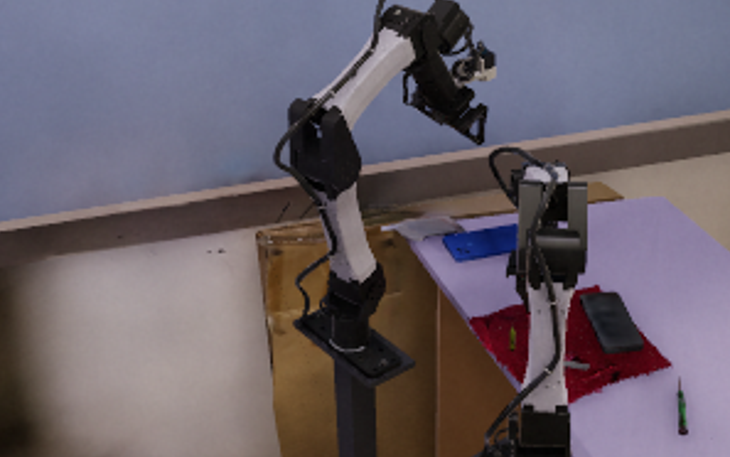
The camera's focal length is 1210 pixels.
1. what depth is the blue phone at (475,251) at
About 7.5 feet.
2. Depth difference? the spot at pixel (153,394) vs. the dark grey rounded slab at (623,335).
Looks like 1.7 feet.
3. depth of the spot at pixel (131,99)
Maybe 7.3 feet.
